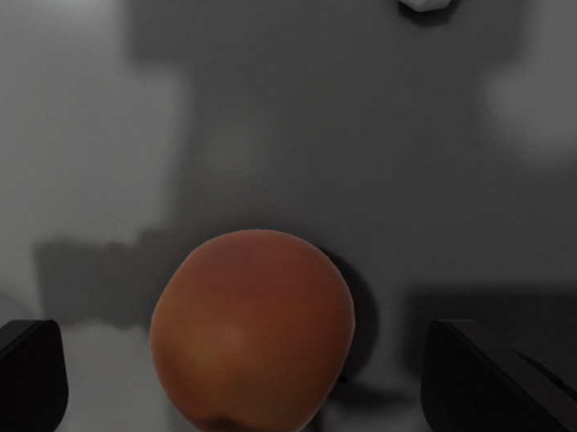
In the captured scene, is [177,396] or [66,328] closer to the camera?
[177,396]

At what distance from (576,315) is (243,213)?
0.103m

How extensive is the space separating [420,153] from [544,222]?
0.133 feet

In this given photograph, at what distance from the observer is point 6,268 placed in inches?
4.06

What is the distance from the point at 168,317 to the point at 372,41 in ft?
0.267

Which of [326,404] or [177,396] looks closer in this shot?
[177,396]

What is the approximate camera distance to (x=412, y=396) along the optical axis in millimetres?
121

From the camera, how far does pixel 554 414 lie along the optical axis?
1.88 inches

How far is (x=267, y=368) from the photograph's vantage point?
0.206ft

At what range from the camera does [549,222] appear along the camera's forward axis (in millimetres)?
112

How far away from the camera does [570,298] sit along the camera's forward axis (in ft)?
0.385

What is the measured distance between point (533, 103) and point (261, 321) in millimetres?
91

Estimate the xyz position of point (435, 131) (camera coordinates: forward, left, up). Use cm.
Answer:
(10.5, -3.8, 2.2)

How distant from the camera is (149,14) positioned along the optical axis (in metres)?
0.094

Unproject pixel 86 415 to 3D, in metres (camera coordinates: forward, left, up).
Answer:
(0.114, 0.066, -0.065)

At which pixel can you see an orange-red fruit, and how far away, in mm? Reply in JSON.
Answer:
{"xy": [232, 344], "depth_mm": 63}

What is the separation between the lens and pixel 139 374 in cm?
11.3

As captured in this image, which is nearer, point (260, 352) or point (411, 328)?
point (260, 352)
